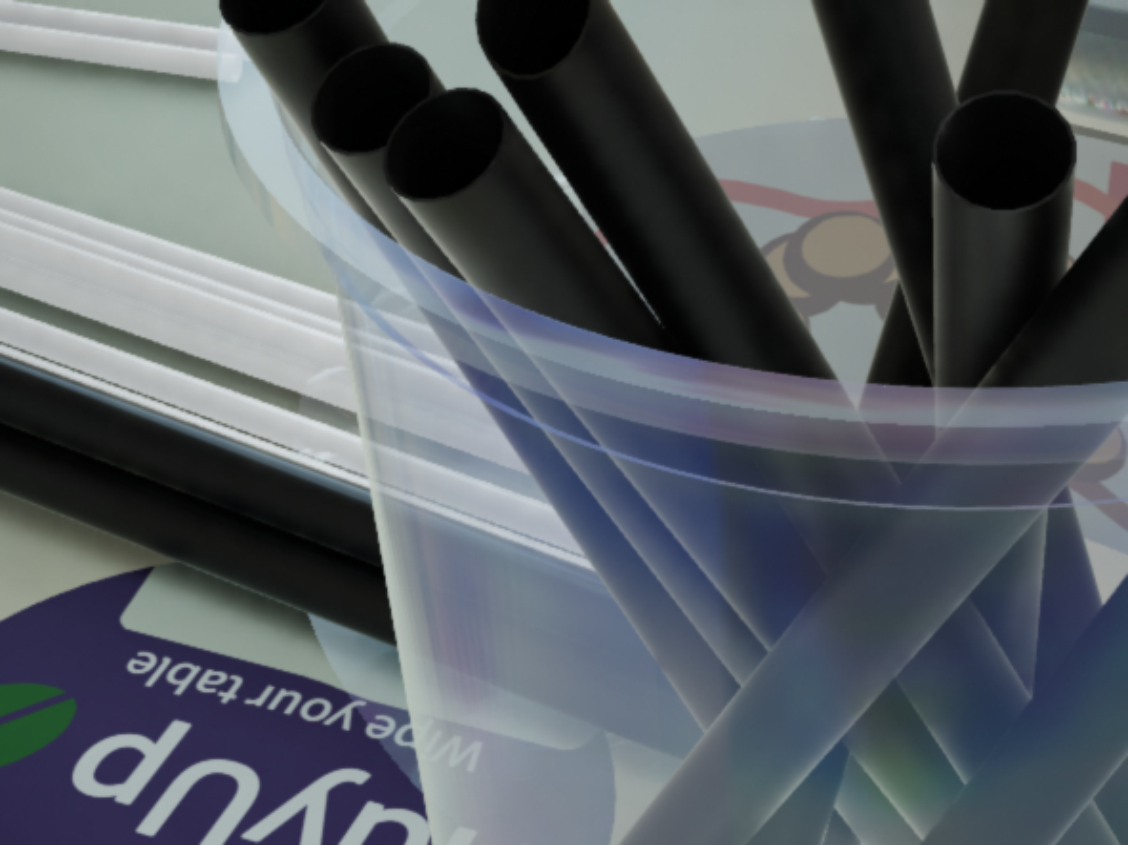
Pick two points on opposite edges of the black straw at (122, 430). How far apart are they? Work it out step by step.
Real size ≈ 1.1 cm
Opposite edges: (110, 463), (133, 402)
Size in pixels = √((133 − 110)² + (463 − 402)²) = 65 px
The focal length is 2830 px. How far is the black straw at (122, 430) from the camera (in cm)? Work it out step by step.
Depth = focal length × real size ÷ size in pixels = 2830 × 1.1 ÷ 65 = 47.9 cm
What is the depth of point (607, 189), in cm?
24.6
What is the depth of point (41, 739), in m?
0.44
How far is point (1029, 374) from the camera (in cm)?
23.3
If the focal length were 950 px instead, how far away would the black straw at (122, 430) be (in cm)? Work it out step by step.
Depth = focal length × real size ÷ size in pixels = 950 × 1.1 ÷ 65 = 16.1 cm
